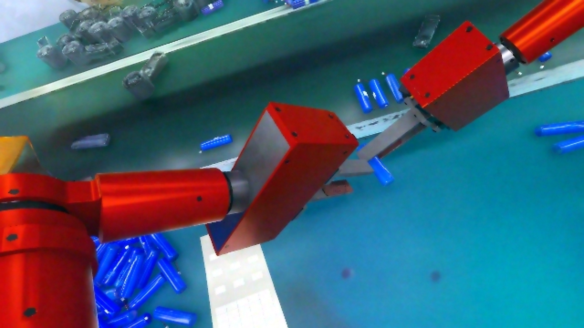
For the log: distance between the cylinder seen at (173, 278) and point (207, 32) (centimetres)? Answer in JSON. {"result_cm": 64.6}
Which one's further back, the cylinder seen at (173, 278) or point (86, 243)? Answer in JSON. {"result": "cylinder seen at (173, 278)"}
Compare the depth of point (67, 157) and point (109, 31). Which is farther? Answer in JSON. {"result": "point (109, 31)"}
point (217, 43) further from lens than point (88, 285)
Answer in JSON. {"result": true}
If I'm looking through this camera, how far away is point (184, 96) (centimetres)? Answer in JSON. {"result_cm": 67.0}
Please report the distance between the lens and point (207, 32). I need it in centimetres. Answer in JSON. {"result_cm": 75.0}
